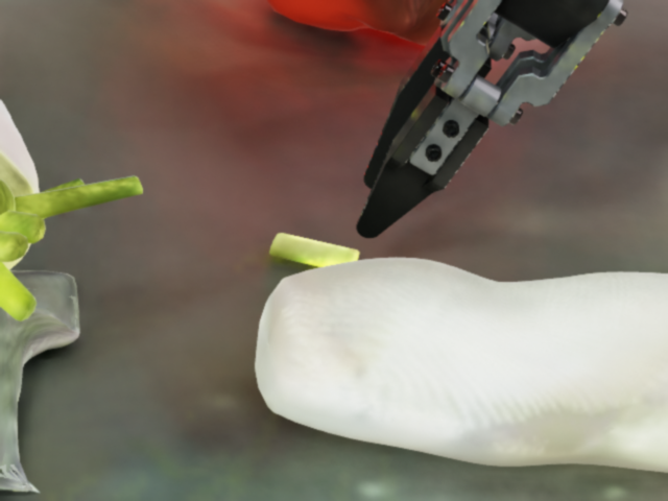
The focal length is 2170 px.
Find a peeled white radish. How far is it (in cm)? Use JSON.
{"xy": [594, 350], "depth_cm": 64.1}
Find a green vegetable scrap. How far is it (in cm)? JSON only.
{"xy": [291, 249], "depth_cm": 73.3}
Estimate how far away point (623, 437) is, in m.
0.64
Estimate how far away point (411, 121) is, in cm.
68.5
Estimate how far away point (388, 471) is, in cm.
63.8
